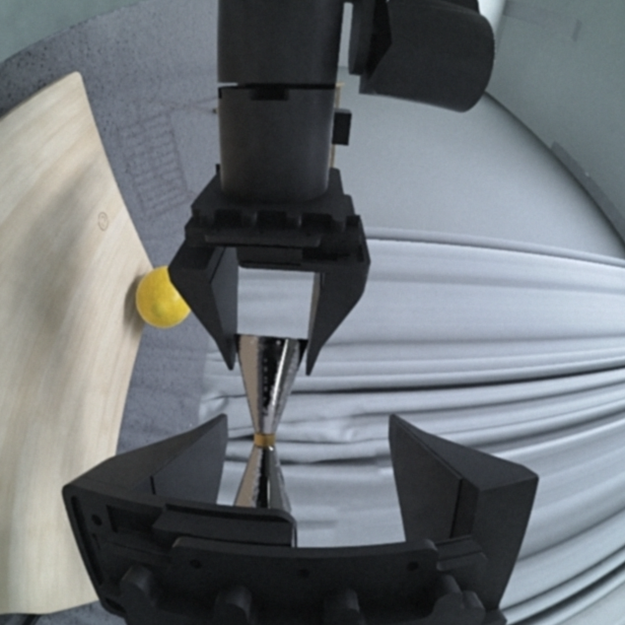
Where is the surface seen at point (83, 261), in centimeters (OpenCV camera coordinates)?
(-19.3, -4.3, 22.5)

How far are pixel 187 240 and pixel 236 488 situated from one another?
558mm

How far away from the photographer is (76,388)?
0.699 feet

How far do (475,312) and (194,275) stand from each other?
0.792 meters

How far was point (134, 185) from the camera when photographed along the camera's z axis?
0.332 metres

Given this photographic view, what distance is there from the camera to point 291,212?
0.139 meters

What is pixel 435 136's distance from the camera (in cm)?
157.4

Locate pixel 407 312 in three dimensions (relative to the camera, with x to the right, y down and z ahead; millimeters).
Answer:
(231, 1, 766)

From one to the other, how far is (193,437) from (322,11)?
0.561ft

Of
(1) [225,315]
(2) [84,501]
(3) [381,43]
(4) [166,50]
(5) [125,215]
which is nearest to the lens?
(2) [84,501]

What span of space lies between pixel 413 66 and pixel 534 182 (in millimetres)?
1874

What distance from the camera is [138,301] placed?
30.3 cm

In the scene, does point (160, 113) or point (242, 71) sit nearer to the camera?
point (242, 71)

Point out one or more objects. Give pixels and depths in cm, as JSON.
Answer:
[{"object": "silver metal jigger", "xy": [265, 376], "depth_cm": 17.5}]

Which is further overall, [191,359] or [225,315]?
[191,359]

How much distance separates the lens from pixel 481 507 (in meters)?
0.063

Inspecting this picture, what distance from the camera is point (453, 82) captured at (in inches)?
4.16

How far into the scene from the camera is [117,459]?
0.252 ft
